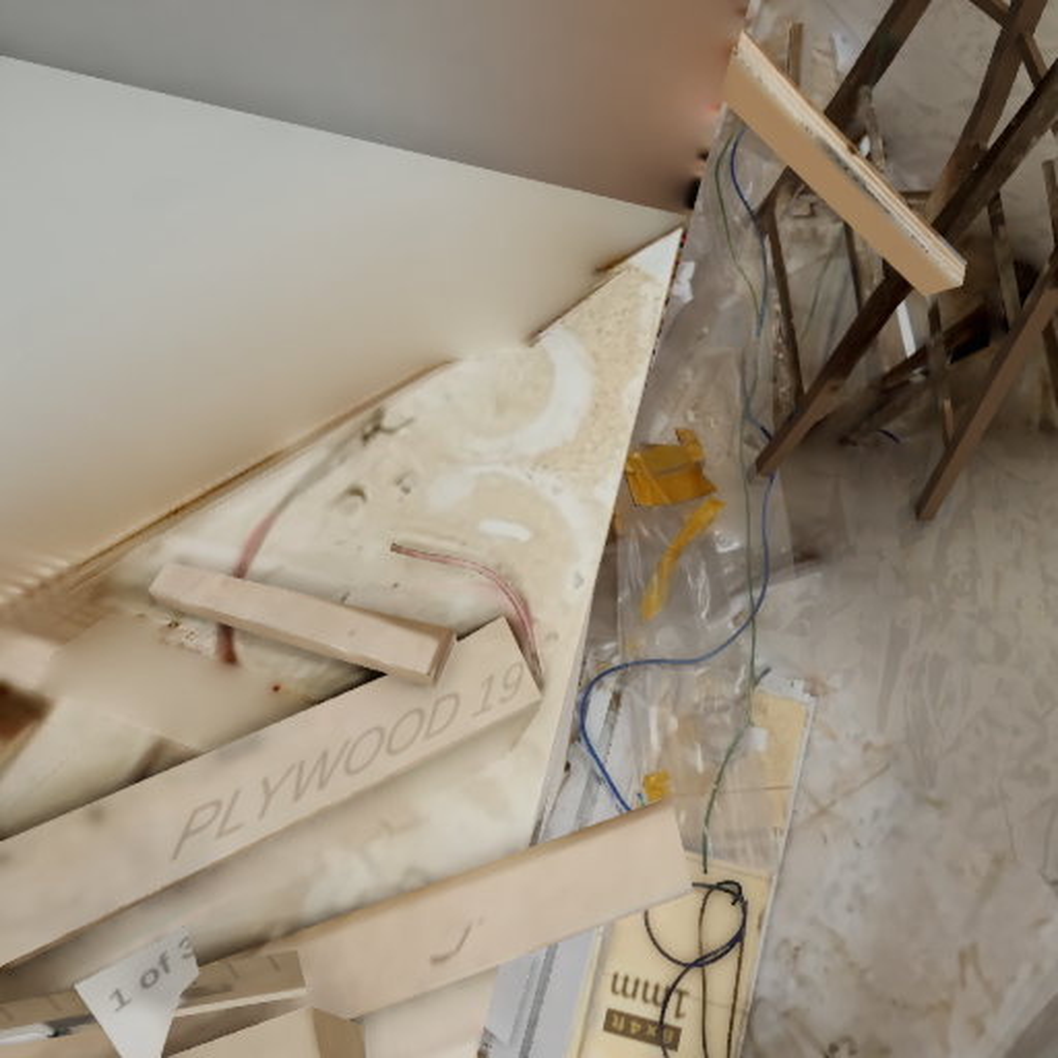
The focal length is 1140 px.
the short plywood offcut at (325, 618) size along longest axis (inches): 6.5
the short plywood offcut at (325, 618) width (real) (inches): 1.0
point-to-point distance the short plywood offcut at (325, 618)–the brown stand at (959, 176) (inches): 61.0
